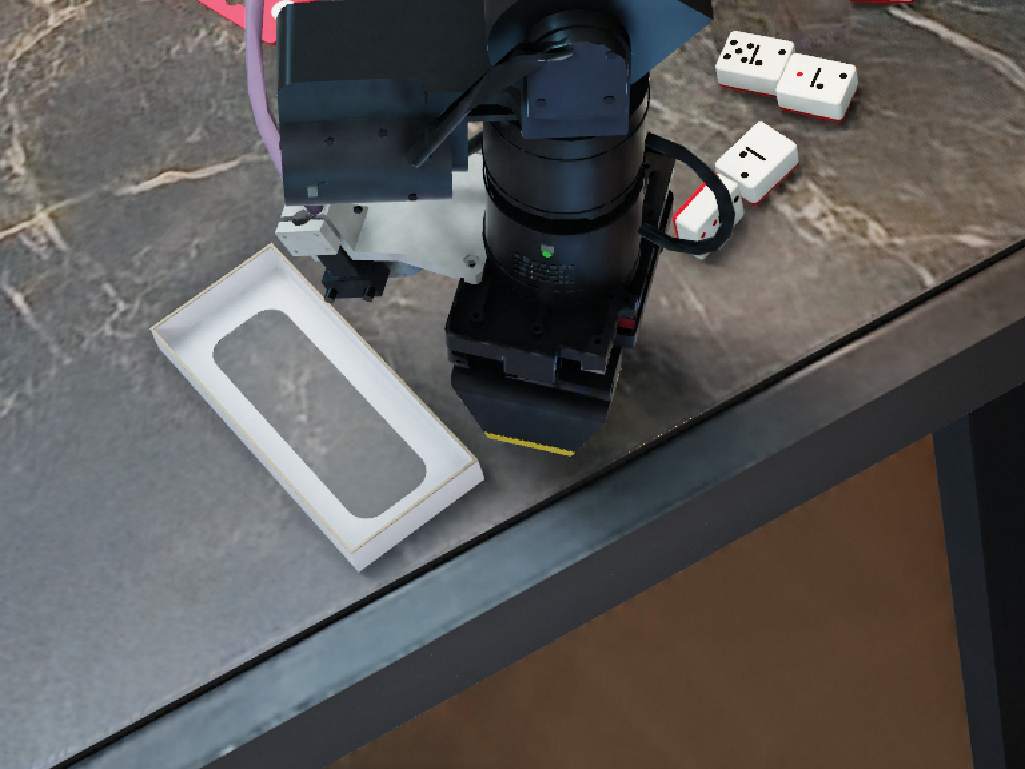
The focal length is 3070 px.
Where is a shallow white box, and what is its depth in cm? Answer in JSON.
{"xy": [342, 397], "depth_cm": 124.9}
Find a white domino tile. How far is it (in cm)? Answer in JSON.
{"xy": [817, 86], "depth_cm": 127.8}
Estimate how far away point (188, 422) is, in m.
1.257
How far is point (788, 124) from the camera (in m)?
1.287
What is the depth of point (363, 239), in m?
1.137
